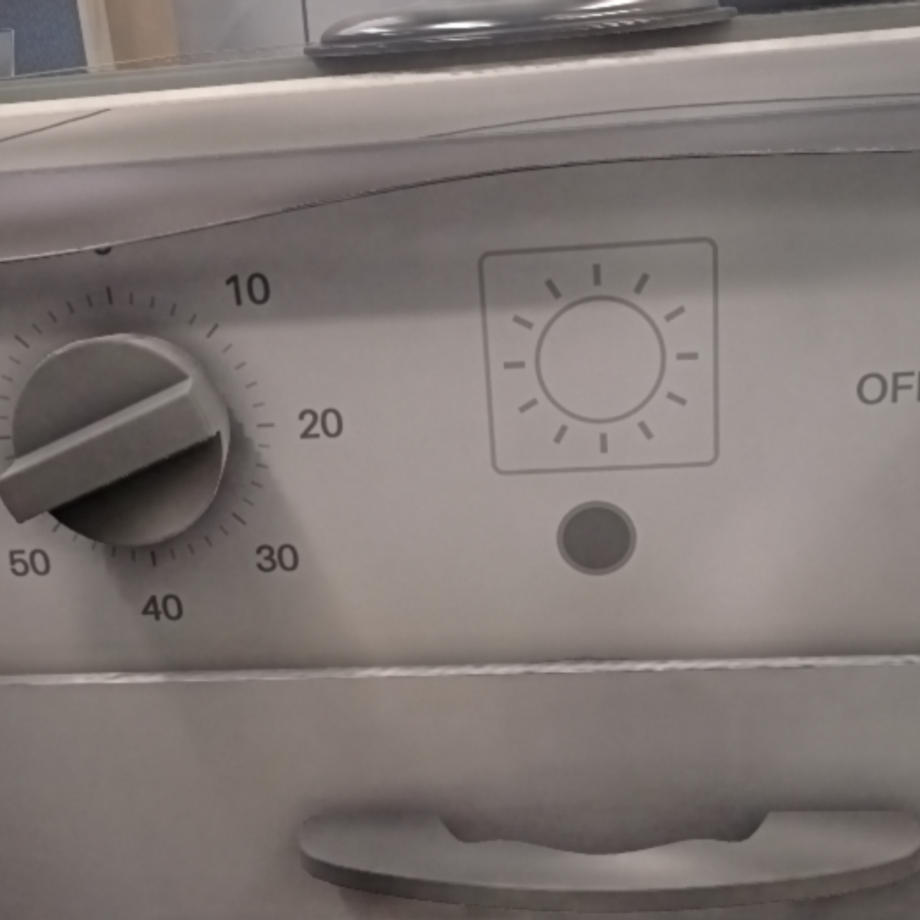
### the depth at the gray stove knob @ (132,473)? Measure in cm. Format: JSON
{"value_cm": 26.7}

### Width across the gray stove knob @ (132,473), please. Measure in cm. Format: JSON
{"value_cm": 4.1}

